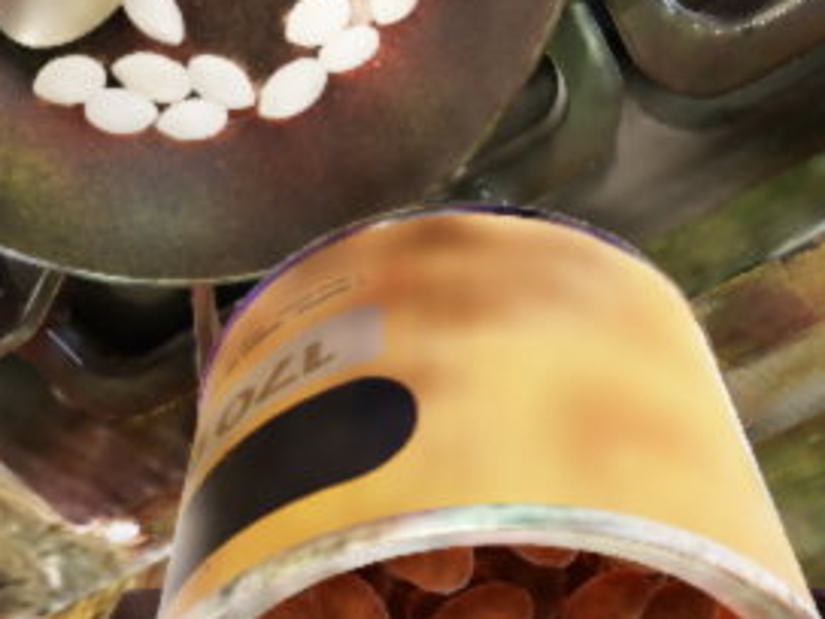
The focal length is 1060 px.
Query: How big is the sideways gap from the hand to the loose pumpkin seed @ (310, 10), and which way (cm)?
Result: 3.0 cm left, more or less.
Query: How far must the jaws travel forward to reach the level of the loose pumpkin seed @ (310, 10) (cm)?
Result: 15.0 cm.
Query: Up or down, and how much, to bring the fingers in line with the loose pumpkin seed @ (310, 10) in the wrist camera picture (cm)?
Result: Roughly 9.6 cm up.
